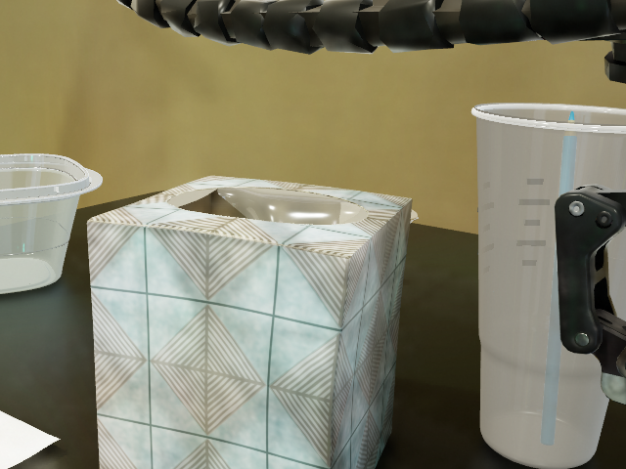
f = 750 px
> Pixel (360,237): more than 10 cm from the lens or not?
A: No B: Yes
B
> Pixel (135,55): more than 60 cm from the lens or not?
A: Yes B: No
A
> Pixel (138,332): more than 18 cm from the lens or not?
A: Yes B: No
A
> Pixel (51,461): more than 20 cm from the lens or not?
A: Yes B: No
A
